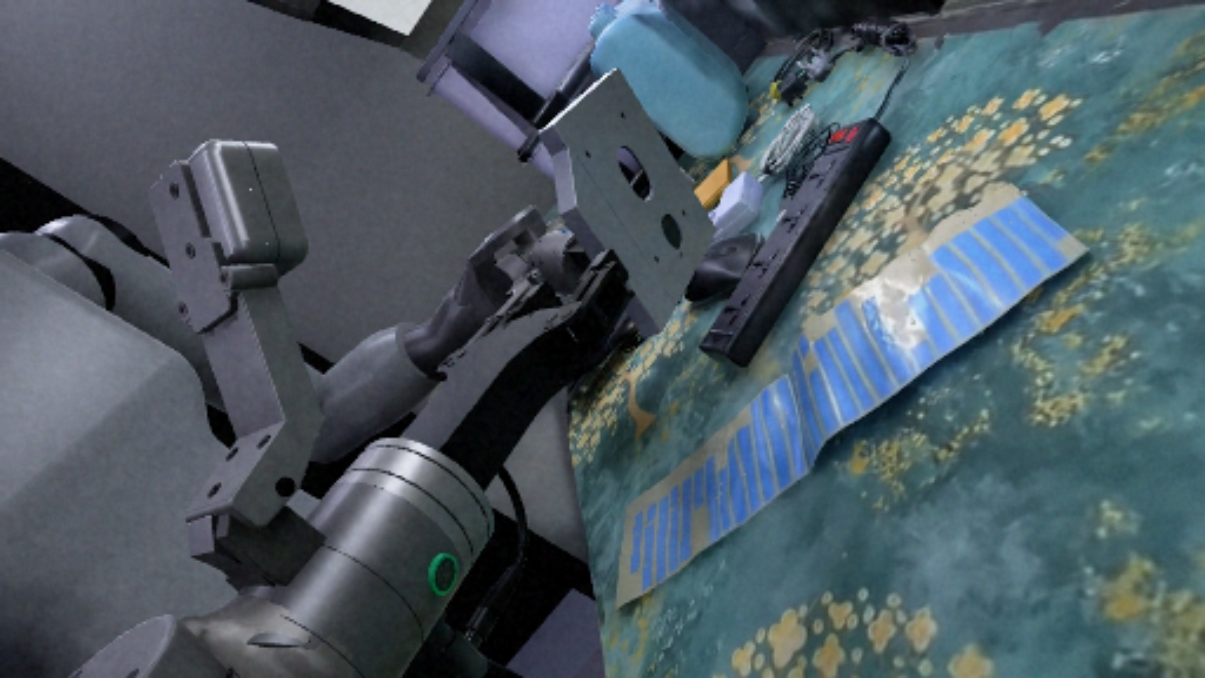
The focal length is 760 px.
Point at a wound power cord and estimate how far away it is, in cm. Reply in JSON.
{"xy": [869, 34], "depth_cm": 74.8}
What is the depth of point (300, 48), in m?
1.945
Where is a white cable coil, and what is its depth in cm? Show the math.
Pixel: (796, 130)
Edge pixels: (762, 172), (813, 113)
Span in the image = sqrt((813 - 762)^2 + (172 - 113)^2) = 78 px
Actual span: about 7.6 cm
Distance from the camera = focal length * actual span / span in the image = 760 * 7.6 / 78 = 74.1 cm
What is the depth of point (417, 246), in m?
2.133
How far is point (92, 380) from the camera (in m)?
0.462
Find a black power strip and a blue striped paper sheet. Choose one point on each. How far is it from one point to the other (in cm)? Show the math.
Black power strip: at (860, 156), depth: about 61.5 cm
Blue striped paper sheet: at (954, 295), depth: about 42.8 cm
Gap across the image: about 12.3 cm
Depth gap = 61.5 - 42.8 = 18.7 cm
Straight-line distance = sqrt(gap across the image^2 + depth gap^2) = sqrt(12.3^2 + 18.7^2) = 22.4 cm
